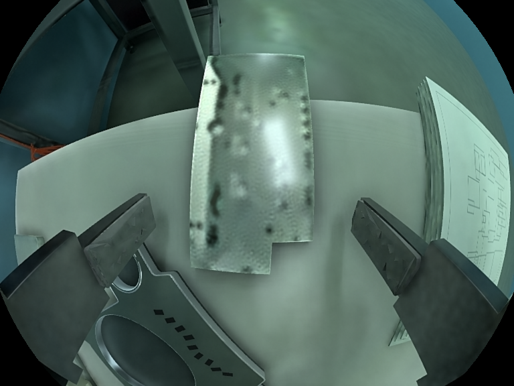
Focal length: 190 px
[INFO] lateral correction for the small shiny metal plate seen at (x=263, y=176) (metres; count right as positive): +0.005
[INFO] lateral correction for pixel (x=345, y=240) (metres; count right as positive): +0.049
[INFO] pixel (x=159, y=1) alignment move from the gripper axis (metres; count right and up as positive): -0.142, +0.243
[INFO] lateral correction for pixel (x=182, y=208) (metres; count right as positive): -0.037
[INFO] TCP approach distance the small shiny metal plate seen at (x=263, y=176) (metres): 0.019
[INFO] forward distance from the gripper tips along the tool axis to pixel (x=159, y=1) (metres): 0.175
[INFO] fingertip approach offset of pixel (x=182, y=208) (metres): 0.019
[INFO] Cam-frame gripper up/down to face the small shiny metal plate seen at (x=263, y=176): up
